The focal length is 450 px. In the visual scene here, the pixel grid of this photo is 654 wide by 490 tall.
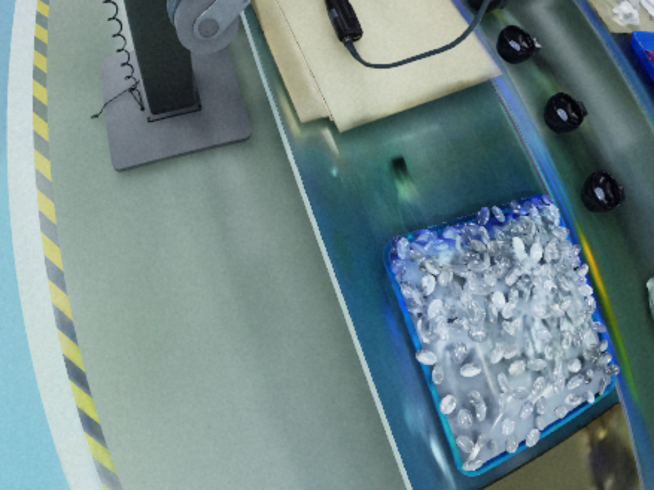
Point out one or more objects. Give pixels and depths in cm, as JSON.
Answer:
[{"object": "blue bin", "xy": [490, 463], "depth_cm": 54.9}]

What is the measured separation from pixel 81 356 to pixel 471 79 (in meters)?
1.277

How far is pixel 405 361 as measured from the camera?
59.2 cm

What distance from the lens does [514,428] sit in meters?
0.558

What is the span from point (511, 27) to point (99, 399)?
143.8cm

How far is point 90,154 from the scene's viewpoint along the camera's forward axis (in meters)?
1.391

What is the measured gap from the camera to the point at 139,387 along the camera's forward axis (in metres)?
1.228

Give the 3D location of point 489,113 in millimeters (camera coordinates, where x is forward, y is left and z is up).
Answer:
(741, -285, 231)

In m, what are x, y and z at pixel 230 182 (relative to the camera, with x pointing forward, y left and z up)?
(1.459, 0.319, 0.204)

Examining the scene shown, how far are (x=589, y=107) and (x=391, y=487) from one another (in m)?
1.203

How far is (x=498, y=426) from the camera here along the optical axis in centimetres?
54.8

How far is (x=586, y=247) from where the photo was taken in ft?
2.301

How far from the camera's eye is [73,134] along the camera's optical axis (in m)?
1.397

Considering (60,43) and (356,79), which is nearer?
(356,79)

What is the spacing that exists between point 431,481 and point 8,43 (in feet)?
6.801

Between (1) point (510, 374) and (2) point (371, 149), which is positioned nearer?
(1) point (510, 374)

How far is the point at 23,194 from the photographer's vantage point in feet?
4.283

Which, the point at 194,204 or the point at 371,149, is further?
the point at 194,204
